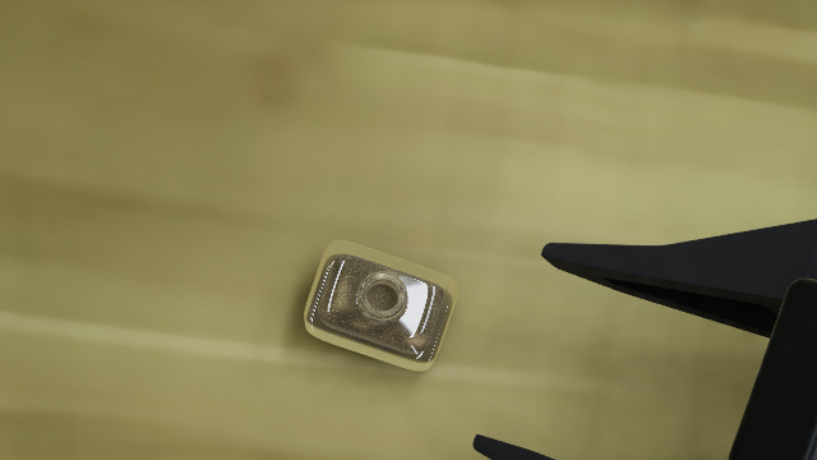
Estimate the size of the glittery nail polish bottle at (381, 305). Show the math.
True size ≈ 3.5 cm
Edges: (312, 283), (446, 327)
Size in the image = √((446 - 312)² + (327 - 283)²) = 141 px
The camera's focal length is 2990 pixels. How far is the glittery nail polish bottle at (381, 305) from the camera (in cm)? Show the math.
Distance from the camera = focal length × true size / size in the image = 2990 × 3.5 / 141 = 74.2 cm
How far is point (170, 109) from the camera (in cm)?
77.2
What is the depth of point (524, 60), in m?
0.776
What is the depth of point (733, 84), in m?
0.777
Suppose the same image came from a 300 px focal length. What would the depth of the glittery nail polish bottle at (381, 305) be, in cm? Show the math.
Distance from the camera = focal length × true size / size in the image = 300 × 3.5 / 141 = 7.4 cm
